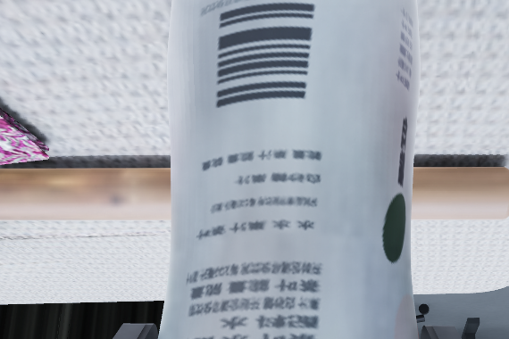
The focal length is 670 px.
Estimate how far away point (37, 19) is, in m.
0.21
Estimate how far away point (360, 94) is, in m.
0.14
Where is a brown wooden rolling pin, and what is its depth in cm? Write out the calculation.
Pixel: (21, 198)
Opposite edges: (74, 168), (74, 220)
Apparent size = 220 − 168 = 52 px
Physical size ≈ 2.3 cm
Depth = focal length × physical size / apparent size = 670 × 2.3 / 52 = 29.6 cm
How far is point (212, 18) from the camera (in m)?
0.14
